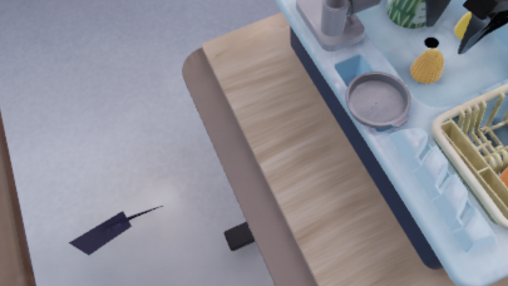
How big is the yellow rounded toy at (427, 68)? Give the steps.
Actual span ≈ 4.0 cm
Endpoints: (427, 50), (427, 83)
Span in pixels = 83 − 50 = 33 px
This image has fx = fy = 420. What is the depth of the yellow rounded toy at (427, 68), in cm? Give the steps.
Depth = focal length × actual span ÷ span in pixels = 420 × 4.0 ÷ 33 = 50.9 cm
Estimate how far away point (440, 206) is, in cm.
38.6
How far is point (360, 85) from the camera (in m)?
0.450
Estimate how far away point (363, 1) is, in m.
0.441
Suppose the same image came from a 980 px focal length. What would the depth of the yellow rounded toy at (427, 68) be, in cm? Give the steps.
Depth = focal length × actual span ÷ span in pixels = 980 × 4.0 ÷ 33 = 118.8 cm
